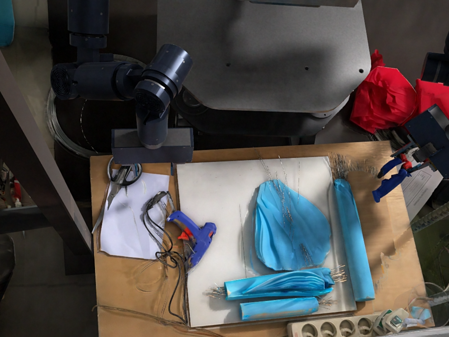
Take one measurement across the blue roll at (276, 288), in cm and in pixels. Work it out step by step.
Actual size ~ 5.1 cm
Endpoints: (275, 274), (278, 296)
Apparent size = sqrt((278 - 275)**2 + (296 - 274)**2) = 22 px
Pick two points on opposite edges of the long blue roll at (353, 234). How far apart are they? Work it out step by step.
Actual size ~ 4.6 cm
Endpoints: (343, 237), (362, 233)
Apparent size = sqrt((362 - 343)**2 + (237 - 233)**2) = 19 px
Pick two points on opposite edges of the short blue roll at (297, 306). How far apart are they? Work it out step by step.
Actual size ~ 23.2 cm
Endpoints: (239, 313), (336, 302)
Apparent size = sqrt((336 - 239)**2 + (313 - 302)**2) = 98 px
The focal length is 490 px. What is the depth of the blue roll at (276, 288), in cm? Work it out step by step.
Distance from the camera = focal length * actual size / apparent size = 490 * 5.1 / 22 = 113.6 cm
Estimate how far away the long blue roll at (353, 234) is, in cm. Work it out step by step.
Distance from the camera = focal length * actual size / apparent size = 490 * 4.6 / 19 = 118.6 cm
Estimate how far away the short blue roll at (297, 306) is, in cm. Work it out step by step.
Distance from the camera = focal length * actual size / apparent size = 490 * 23.2 / 98 = 116.0 cm
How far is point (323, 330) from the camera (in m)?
1.11
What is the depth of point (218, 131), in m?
1.25
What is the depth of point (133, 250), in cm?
112.7
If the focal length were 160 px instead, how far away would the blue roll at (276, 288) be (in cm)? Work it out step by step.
Distance from the camera = focal length * actual size / apparent size = 160 * 5.1 / 22 = 37.1 cm
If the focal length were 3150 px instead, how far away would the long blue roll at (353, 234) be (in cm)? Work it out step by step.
Distance from the camera = focal length * actual size / apparent size = 3150 * 4.6 / 19 = 762.6 cm
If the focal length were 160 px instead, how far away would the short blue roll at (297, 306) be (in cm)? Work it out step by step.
Distance from the camera = focal length * actual size / apparent size = 160 * 23.2 / 98 = 37.9 cm
